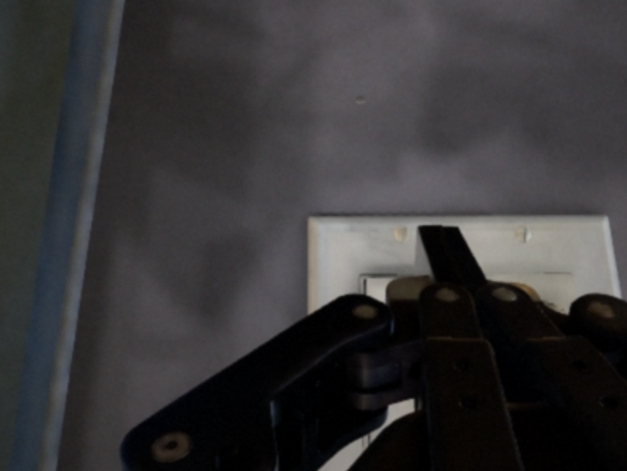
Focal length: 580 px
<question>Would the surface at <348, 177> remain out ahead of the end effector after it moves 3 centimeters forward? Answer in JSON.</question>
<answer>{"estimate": true}</answer>
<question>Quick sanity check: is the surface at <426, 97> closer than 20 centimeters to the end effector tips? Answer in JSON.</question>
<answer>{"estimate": true}</answer>
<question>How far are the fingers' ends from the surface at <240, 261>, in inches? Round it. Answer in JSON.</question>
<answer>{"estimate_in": 3}</answer>
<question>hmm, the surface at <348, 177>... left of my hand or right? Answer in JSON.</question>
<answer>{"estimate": "left"}</answer>
